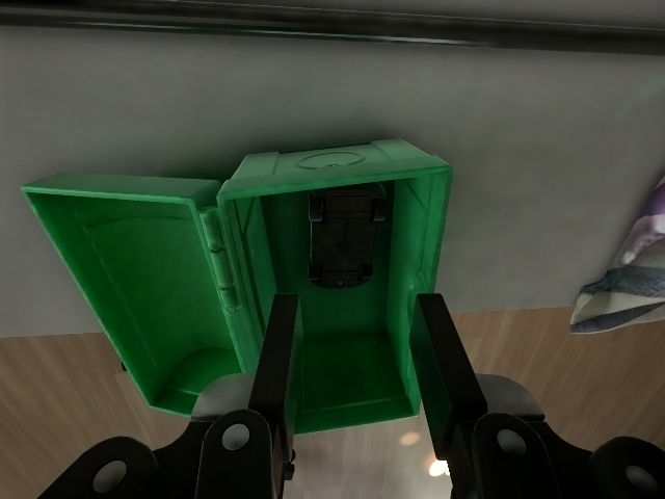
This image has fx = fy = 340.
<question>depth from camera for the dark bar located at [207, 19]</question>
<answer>12.0 cm</answer>
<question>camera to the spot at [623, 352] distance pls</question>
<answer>133.8 cm</answer>
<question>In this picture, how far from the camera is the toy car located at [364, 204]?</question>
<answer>14.2 cm</answer>
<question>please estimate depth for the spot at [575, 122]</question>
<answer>17.0 cm</answer>
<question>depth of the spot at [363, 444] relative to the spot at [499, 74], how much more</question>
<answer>128.2 cm</answer>
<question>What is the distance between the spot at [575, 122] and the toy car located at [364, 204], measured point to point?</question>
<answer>12.2 cm</answer>
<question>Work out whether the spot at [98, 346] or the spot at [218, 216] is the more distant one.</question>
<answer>the spot at [98, 346]</answer>
